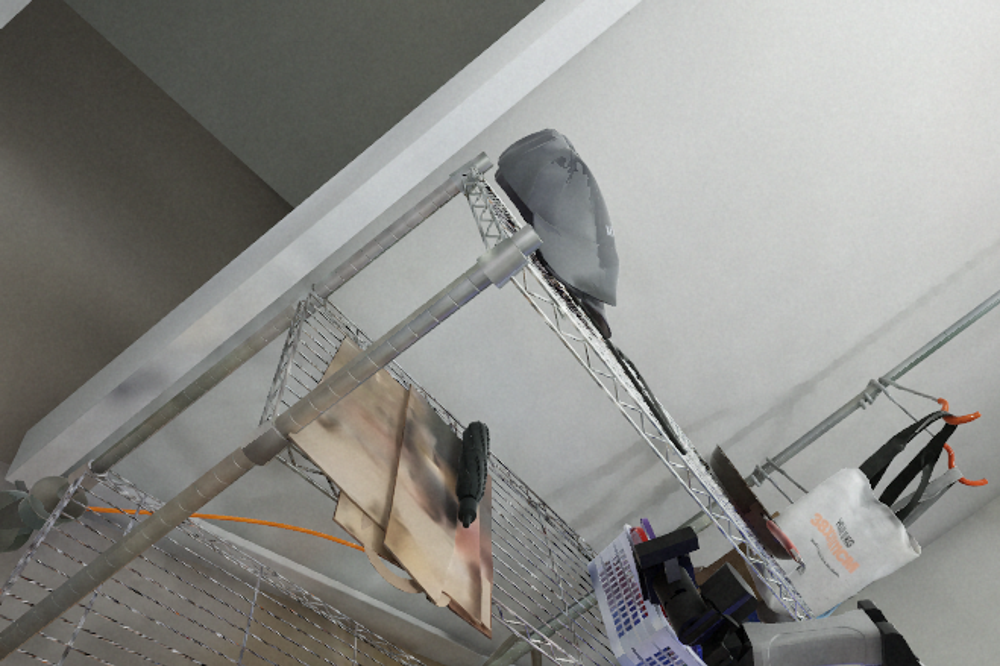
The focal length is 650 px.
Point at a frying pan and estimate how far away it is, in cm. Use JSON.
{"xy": [757, 522], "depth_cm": 112.0}
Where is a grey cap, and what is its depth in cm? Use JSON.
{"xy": [566, 222], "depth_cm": 73.3}
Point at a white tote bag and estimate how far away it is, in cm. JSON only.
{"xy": [838, 542], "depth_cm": 140.3}
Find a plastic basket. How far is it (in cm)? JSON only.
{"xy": [654, 640], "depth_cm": 106.0}
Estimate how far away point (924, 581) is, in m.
2.497
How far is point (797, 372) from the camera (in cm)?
176.4
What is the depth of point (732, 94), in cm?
123.2
